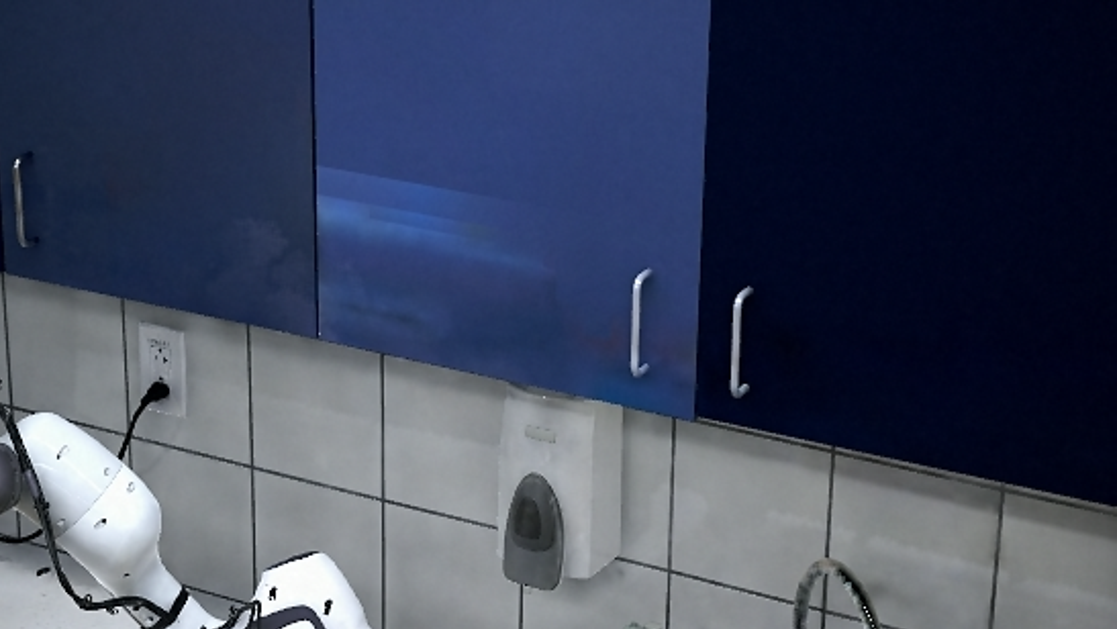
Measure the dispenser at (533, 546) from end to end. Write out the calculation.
Real size ≈ 14.1 cm
Edge pixels: (533, 472), (533, 587)
Size in pixels = 587 - 472 = 115 px
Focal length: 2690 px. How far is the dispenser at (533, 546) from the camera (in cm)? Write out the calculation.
Distance from the camera = focal length × real size / size in pixels = 2690 × 14.1 / 115 = 329.8 cm
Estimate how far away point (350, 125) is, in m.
2.802
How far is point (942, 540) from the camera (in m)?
3.019
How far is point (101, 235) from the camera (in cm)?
302.5
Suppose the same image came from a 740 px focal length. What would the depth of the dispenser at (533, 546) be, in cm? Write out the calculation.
Distance from the camera = focal length × real size / size in pixels = 740 × 14.1 / 115 = 90.7 cm
